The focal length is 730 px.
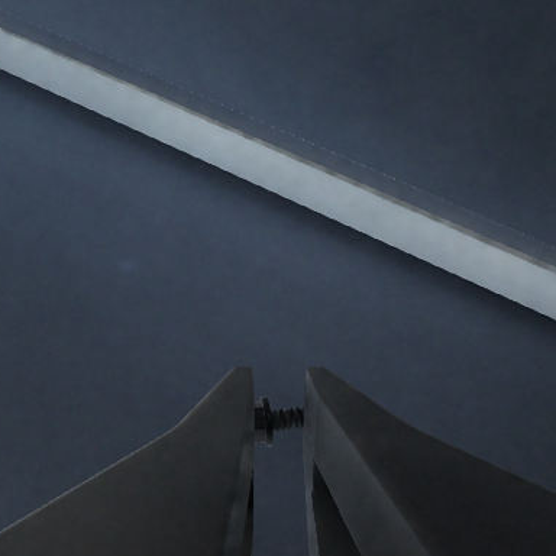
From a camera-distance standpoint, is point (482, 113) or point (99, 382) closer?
point (482, 113)

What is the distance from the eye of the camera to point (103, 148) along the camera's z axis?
0.628 feet

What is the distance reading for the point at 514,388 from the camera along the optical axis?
18.3 centimetres

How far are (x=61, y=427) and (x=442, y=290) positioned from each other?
0.10 metres

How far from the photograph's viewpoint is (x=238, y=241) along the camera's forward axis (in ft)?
0.62

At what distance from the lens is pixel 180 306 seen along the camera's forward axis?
0.18 m

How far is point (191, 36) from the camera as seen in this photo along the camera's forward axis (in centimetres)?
11.4

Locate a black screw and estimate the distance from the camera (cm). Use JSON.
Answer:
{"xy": [278, 419], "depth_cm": 10.8}

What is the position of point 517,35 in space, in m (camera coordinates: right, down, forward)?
(0.026, -0.027, 0.082)

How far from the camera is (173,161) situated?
192 mm

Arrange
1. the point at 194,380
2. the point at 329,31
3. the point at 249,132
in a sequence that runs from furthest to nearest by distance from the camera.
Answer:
the point at 194,380 → the point at 249,132 → the point at 329,31

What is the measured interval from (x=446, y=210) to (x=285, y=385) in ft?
0.19

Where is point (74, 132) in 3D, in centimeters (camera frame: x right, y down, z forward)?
(-5.4, -3.8, 19.2)

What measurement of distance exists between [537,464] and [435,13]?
0.13 m

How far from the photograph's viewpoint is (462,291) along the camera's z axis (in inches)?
7.39

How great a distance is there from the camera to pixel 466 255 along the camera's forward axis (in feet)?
0.55

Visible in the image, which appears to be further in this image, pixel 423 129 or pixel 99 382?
pixel 99 382

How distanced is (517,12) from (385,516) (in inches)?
2.12
